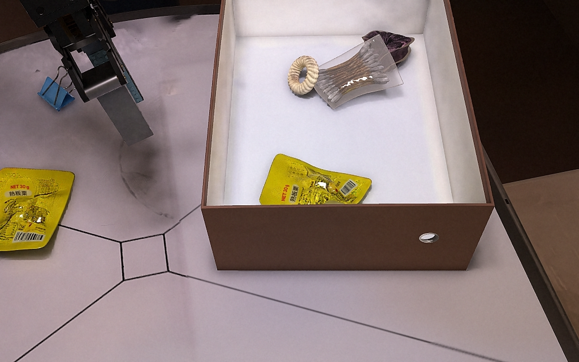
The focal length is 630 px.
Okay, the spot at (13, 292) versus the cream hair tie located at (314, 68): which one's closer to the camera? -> The spot at (13, 292).
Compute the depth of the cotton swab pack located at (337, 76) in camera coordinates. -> 0.731 metres.
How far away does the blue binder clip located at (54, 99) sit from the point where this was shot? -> 0.759 metres.
